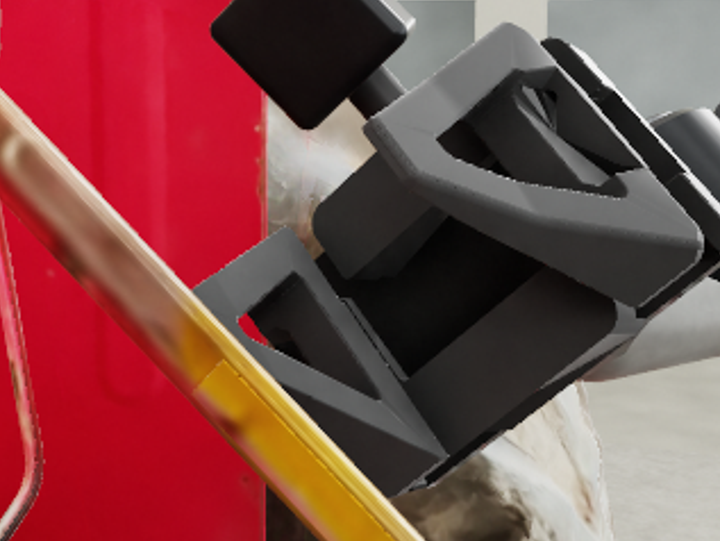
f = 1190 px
Prompt: Can you tell how far the long red lever at <19, 380> is from the camera?
a. 5 inches b. 11 inches c. 2 inches d. 23 inches
Response: d

Prompt: Does the spot at <325, 235> lie farther from the camera than the combination spanner at <316, 485>?
a. No b. Yes
Response: b

Prompt: In this image, is the spot at <441, 358> over 30 inches away from the camera?
a. No b. Yes
Response: a

Prompt: How much is the distance from the long red lever at <19, 380> to the combination spanner at <316, 485>?
a. 17 inches b. 11 inches
Response: a

Prompt: Identify the one closer to the camera: the spot at <371, 3> or the spot at <191, 230>.
a. the spot at <371, 3> b. the spot at <191, 230>
Response: a

Prompt: From where this photo was taken, how far away is the spot at <164, 469>?
a. 15 inches b. 29 inches
Response: b

Prompt: What's the camera's distance to the spot at <475, 408>?
a. 6 inches b. 3 inches c. 11 inches
Response: c

